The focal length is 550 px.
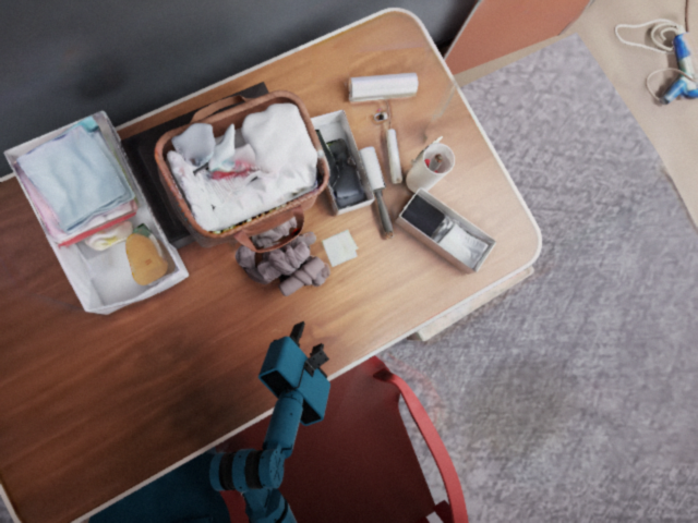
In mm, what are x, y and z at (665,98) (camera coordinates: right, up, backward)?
(1289, 663, -2221)

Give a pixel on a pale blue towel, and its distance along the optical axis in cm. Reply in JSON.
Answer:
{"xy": [59, 168], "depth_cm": 108.2}

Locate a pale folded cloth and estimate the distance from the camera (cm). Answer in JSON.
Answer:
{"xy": [335, 247], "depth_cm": 128.2}

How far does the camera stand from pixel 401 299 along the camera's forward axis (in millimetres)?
1290

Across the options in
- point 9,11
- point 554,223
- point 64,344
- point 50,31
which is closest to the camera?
point 9,11

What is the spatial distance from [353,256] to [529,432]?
1.162 m

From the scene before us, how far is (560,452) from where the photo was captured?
2011 mm

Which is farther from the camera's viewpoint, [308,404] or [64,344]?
[64,344]

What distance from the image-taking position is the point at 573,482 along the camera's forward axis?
2003 millimetres

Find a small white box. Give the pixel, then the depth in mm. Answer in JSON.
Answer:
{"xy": [327, 126], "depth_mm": 1319}

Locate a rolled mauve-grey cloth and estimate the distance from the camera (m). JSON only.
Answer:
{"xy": [287, 286], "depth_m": 1.187}

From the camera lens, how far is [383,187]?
128.6 cm

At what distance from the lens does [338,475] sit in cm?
140.4

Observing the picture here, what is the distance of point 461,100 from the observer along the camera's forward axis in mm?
1377

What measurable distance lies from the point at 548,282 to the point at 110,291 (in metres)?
1.566

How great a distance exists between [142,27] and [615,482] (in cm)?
212.3

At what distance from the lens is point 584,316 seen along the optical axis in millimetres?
2094

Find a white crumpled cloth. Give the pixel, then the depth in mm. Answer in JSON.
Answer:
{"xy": [273, 137], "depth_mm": 1022}

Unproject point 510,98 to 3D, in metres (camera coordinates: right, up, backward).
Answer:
(0.646, 0.650, -2.177)

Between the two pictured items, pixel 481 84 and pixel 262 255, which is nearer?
pixel 262 255

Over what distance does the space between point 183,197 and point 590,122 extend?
1.800 meters

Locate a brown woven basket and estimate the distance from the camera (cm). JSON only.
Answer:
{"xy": [173, 195], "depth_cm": 99.7}

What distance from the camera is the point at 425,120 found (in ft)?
4.455
